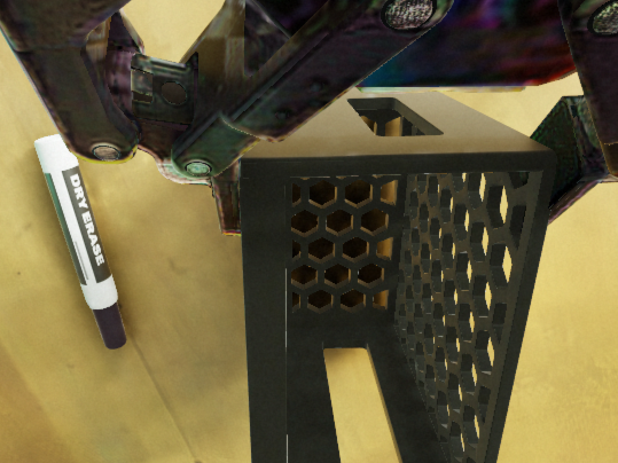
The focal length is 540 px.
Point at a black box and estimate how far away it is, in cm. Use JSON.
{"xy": [432, 127], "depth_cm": 16.4}
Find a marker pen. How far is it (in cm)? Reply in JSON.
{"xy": [86, 237], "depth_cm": 27.6}
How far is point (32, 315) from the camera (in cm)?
31.4
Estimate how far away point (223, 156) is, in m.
0.111
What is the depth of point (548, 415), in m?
0.341
